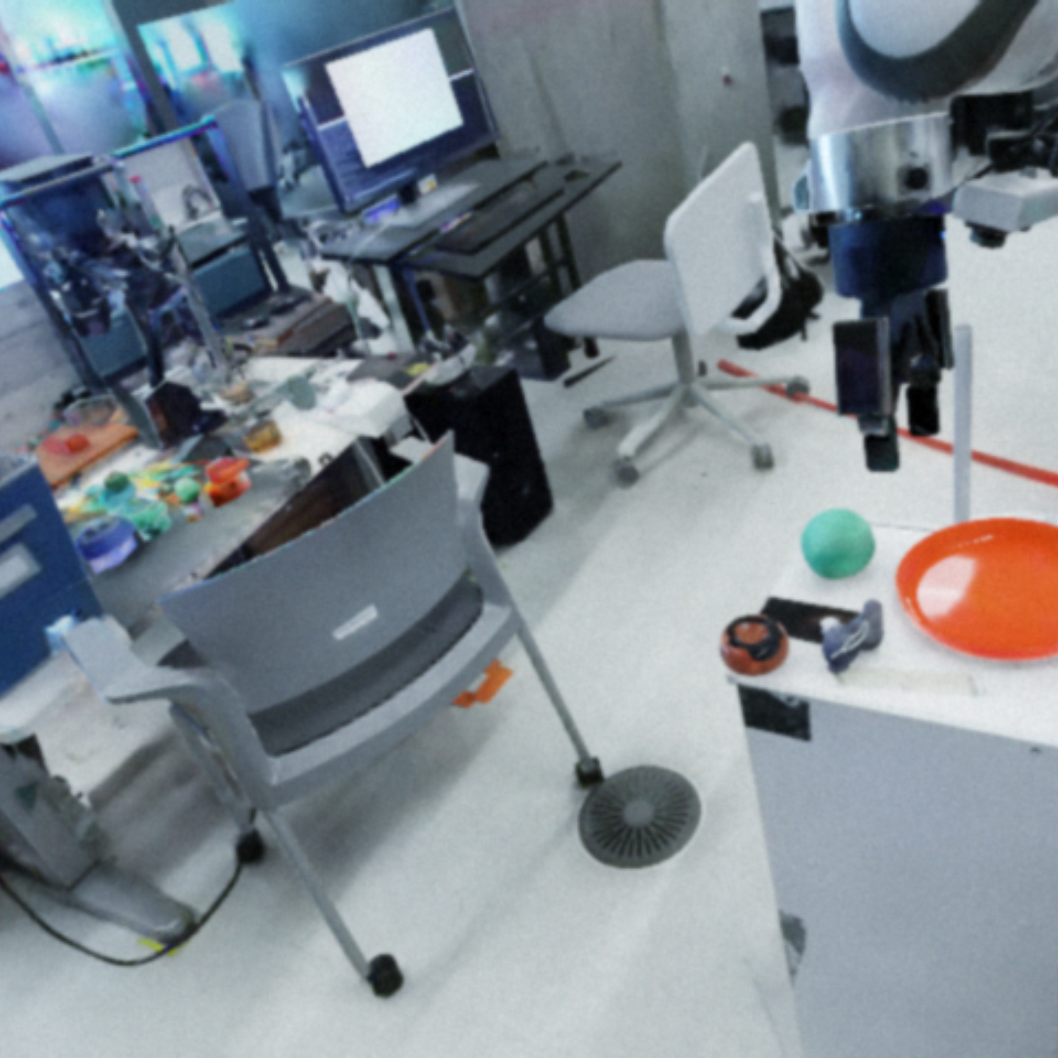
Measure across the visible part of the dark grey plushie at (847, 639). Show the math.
True size ≈ 5.6 cm
Opposite edges: (822, 650), (883, 624)
Apparent size = √((883 − 822)² + (650 − 624)²) = 66 px
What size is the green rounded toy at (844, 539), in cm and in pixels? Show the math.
True size ≈ 6.6 cm
Opposite edges: (806, 559), (870, 527)
Apparent size = √((870 − 806)² + (559 − 527)²) = 72 px
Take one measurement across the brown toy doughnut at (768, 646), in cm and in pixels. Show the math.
True size ≈ 5.9 cm
Opposite edges: (719, 645), (789, 645)
Apparent size = 789 − 719 = 70 px
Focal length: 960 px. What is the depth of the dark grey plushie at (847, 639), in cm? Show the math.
Depth = focal length × true size ÷ apparent size = 960 × 5.6 ÷ 66 = 81.5 cm
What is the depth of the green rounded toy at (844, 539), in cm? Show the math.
Depth = focal length × true size ÷ apparent size = 960 × 6.6 ÷ 72 = 88.0 cm
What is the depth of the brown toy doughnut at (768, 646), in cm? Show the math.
Depth = focal length × true size ÷ apparent size = 960 × 5.9 ÷ 70 = 80.9 cm
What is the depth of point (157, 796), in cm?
202.2
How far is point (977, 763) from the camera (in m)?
0.75
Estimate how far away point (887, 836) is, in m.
0.85
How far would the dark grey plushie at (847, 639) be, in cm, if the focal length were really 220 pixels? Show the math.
Depth = focal length × true size ÷ apparent size = 220 × 5.6 ÷ 66 = 18.7 cm
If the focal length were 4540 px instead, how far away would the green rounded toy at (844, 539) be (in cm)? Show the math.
Depth = focal length × true size ÷ apparent size = 4540 × 6.6 ÷ 72 = 416.2 cm
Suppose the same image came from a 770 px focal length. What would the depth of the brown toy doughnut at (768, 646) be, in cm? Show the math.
Depth = focal length × true size ÷ apparent size = 770 × 5.9 ÷ 70 = 64.9 cm
